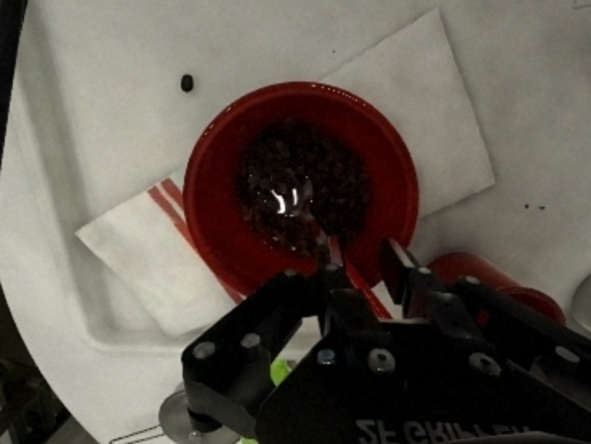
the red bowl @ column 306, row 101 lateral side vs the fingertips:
left
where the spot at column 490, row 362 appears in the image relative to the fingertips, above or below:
below
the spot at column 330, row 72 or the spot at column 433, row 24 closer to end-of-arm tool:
the spot at column 330, row 72
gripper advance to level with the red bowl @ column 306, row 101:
4.6 centimeters
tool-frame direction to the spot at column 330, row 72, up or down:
up
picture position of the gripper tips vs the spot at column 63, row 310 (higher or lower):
higher
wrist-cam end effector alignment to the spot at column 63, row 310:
left by 29.5 centimeters; down by 11.6 centimeters
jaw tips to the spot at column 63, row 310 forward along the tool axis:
9.8 centimeters
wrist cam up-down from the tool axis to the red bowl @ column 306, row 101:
up by 8.6 centimeters
